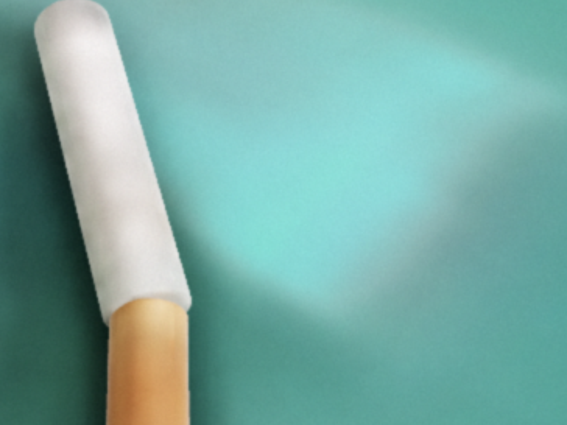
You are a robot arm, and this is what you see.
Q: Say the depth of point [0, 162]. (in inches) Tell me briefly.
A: About 6.5 inches from the camera.
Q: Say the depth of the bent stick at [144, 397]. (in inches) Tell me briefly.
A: About 5.2 inches from the camera.
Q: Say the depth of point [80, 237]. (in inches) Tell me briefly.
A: About 6.3 inches from the camera.
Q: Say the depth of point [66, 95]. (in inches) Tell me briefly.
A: About 6.3 inches from the camera.
